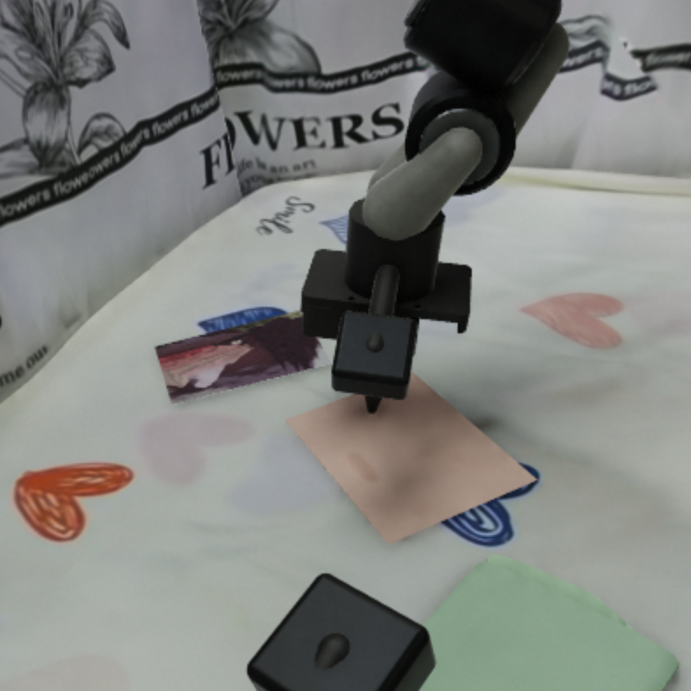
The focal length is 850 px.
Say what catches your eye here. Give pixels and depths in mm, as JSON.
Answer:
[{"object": "flat pink rectangle", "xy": [421, 479], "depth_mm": 536}]

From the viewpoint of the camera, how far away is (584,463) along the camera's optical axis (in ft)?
1.778

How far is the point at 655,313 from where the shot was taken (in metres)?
0.681

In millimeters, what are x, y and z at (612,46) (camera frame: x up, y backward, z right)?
(254, -790, 226)

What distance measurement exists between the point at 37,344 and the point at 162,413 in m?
0.140

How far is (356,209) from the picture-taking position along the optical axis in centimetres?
52.5

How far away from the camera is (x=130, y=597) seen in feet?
1.544

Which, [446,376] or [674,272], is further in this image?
[674,272]

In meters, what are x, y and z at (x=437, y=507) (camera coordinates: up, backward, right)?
(-0.098, -0.514, 0.054)

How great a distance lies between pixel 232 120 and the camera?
0.934 m

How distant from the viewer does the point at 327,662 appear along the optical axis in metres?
0.242

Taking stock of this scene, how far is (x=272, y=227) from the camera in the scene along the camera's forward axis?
88.2cm

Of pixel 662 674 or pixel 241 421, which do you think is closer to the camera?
pixel 662 674

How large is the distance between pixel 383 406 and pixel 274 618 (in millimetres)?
195

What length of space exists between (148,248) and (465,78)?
0.428m

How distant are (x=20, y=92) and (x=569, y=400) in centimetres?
44.6

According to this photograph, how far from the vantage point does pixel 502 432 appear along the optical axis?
1.882 ft
